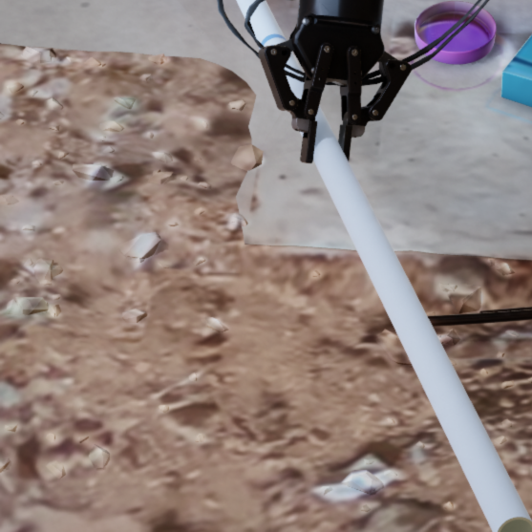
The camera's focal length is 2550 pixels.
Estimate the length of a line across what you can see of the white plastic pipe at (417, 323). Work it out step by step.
Actual size ~ 2.7 cm
Opposite edges: (397, 333), (428, 318)
Size in pixels = sqrt((428 - 397)**2 + (333 - 318)**2) = 34 px
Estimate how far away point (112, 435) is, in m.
2.26
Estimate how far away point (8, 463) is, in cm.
222.9
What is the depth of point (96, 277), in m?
2.42
